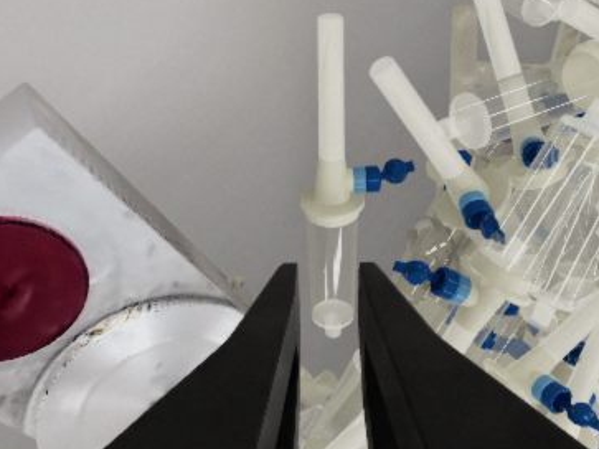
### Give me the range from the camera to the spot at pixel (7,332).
122mm

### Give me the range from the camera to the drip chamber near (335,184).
165mm

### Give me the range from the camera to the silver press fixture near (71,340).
131mm

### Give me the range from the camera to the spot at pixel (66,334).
130mm

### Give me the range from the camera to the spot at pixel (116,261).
127mm

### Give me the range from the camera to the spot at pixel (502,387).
68mm

